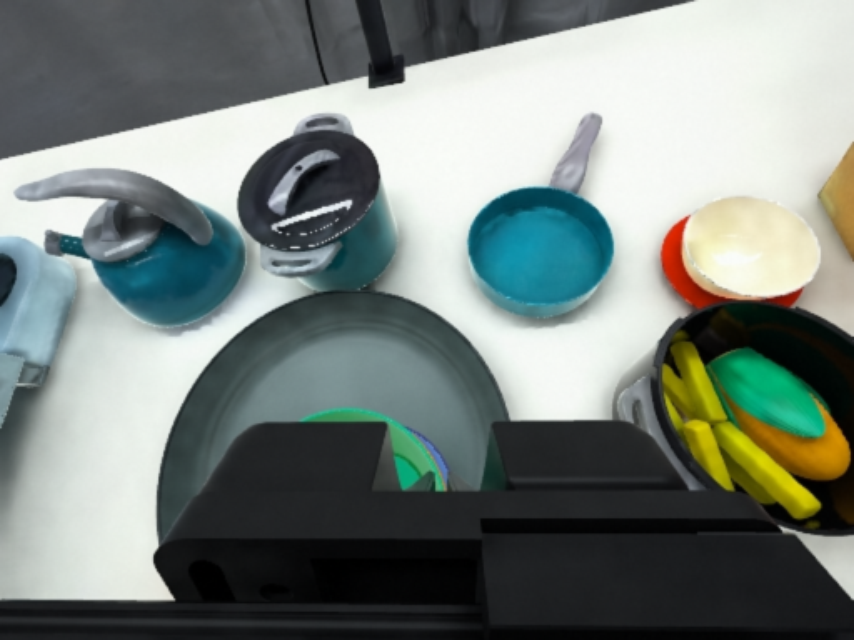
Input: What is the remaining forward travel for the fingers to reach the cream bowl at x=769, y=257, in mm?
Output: Approximately 173mm
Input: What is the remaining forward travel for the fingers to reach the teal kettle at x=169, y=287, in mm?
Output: Approximately 180mm
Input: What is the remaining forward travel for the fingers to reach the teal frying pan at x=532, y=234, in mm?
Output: Approximately 227mm
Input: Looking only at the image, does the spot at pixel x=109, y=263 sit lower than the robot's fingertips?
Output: No
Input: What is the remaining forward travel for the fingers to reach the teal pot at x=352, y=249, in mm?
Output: Approximately 170mm
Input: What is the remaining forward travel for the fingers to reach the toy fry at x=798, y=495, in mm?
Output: Approximately 22mm
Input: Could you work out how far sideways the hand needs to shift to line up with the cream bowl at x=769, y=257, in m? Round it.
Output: Right: 0.25m
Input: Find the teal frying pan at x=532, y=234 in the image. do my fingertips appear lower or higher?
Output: Lower
